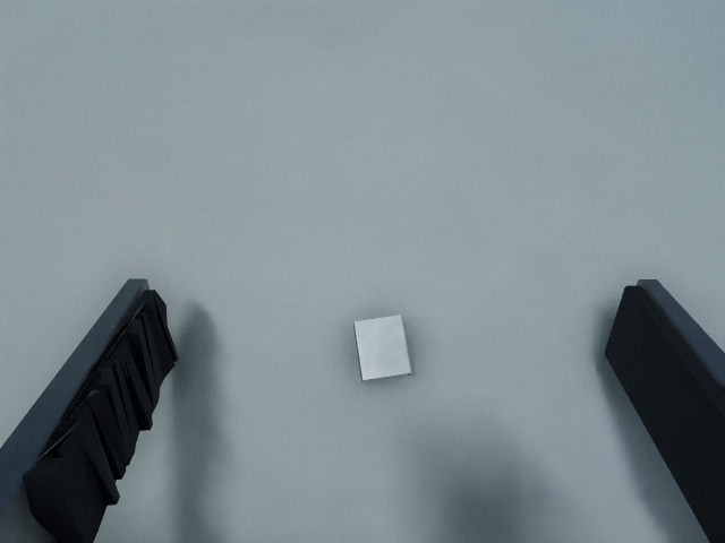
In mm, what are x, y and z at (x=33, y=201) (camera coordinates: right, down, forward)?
(-89, -19, 146)

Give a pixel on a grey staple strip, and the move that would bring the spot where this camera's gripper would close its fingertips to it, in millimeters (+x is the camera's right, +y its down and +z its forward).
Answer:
(376, 362), offset (-3, 11, 10)

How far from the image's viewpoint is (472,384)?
132 mm

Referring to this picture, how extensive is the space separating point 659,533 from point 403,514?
5.8cm

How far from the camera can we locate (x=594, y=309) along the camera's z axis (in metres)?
0.137

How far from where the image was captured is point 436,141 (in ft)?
0.496

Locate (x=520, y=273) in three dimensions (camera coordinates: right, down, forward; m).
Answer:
(0.041, 0.000, 0.140)

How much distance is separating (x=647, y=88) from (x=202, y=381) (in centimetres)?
14.7

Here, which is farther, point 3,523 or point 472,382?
point 472,382

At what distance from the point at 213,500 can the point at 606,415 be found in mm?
94

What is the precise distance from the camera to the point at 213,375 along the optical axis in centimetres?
13.3

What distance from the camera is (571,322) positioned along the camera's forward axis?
0.136m

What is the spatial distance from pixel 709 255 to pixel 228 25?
0.150m

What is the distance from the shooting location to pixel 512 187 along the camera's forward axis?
14.7 cm

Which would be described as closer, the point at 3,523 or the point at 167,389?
the point at 3,523

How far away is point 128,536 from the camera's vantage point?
0.401 feet

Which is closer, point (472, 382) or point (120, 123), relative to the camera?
point (472, 382)

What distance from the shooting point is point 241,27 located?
0.163m
